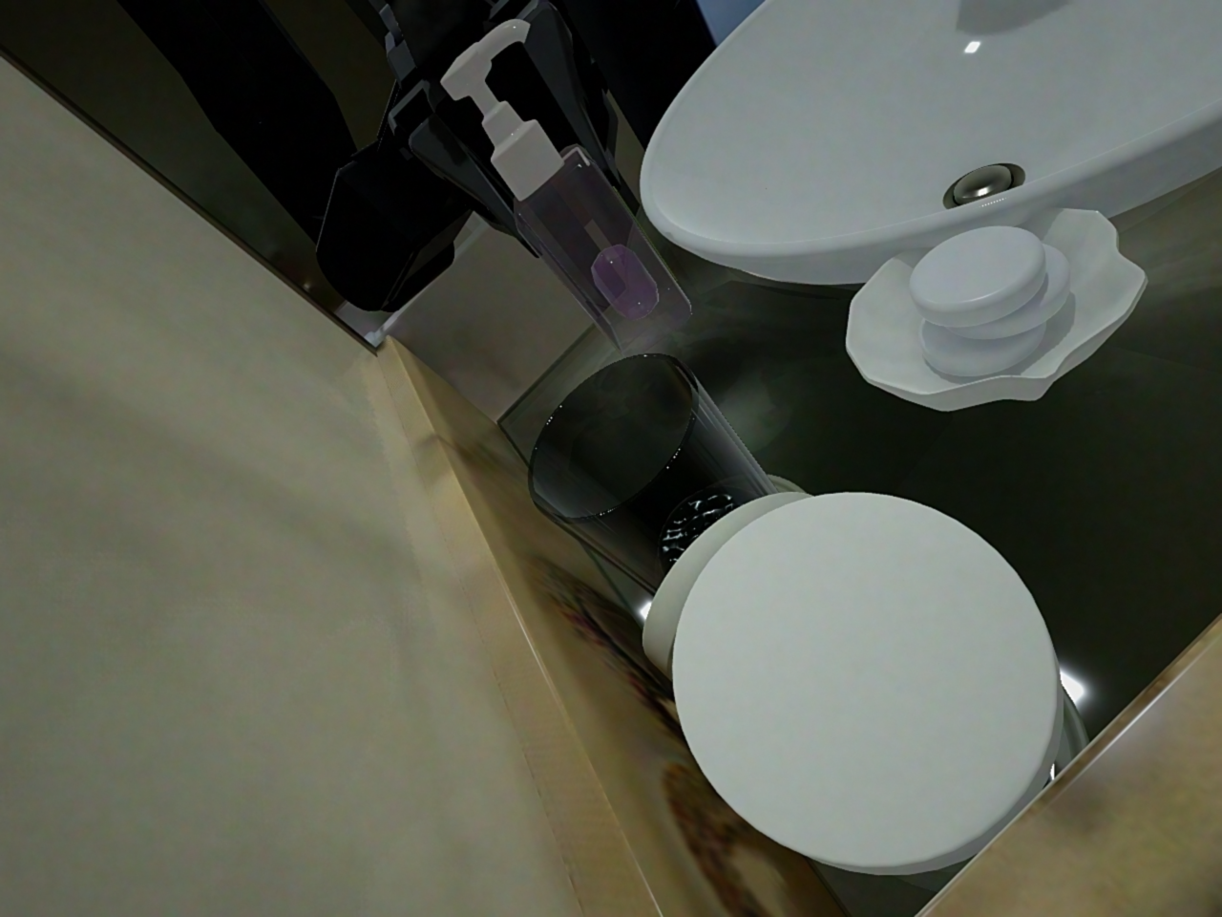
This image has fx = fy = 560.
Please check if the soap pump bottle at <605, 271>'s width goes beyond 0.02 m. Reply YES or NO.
YES
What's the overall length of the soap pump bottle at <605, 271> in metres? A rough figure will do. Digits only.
0.09
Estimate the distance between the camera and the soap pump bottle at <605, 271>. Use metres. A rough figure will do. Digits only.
0.26
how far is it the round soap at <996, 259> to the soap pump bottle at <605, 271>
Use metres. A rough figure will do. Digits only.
0.15
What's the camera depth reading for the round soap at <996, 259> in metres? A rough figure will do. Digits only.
0.21
